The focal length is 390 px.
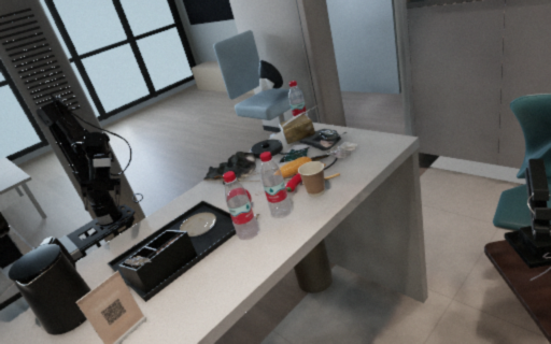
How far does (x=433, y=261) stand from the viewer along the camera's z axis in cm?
193.2

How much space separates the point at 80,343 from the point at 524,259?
1032mm

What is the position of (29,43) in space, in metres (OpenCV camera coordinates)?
(-1.292, -0.676, 2.032)

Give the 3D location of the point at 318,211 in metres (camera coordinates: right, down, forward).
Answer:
(0.124, 0.115, 1.131)

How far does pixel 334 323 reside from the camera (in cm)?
175.8

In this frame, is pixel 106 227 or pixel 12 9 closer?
pixel 106 227

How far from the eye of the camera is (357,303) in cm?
182.0

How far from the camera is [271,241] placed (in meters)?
1.061

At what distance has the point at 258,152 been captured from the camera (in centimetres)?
153.1

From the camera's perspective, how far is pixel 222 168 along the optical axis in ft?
4.808

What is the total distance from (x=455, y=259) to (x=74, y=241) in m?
1.704

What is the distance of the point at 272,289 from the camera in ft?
6.644

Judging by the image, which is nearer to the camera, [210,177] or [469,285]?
[210,177]

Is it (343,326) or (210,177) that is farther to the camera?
(343,326)

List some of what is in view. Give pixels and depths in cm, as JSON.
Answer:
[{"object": "clear bottle", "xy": [272, 182], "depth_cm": 108.0}, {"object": "tan cup", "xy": [312, 171], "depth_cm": 122.2}, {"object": "black kettle", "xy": [50, 281], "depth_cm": 88.8}, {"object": "pink sign", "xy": [106, 318], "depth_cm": 83.8}, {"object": "black organizer box", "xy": [175, 261], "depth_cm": 101.9}]

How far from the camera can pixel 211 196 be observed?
135.8 centimetres

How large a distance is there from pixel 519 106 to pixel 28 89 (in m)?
2.363

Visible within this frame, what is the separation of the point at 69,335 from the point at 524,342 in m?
1.571
